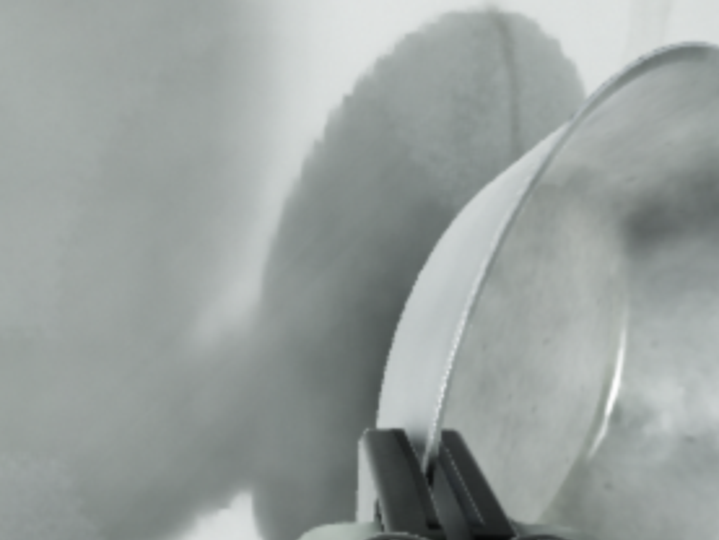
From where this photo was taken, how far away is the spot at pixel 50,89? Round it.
Maybe 14 cm.
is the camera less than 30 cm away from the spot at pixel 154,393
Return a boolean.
True
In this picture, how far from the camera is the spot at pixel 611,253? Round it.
I'd estimate 24 cm.
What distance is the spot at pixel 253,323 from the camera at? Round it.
Close to 18 cm.
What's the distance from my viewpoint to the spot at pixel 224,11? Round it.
Its depth is about 16 cm.
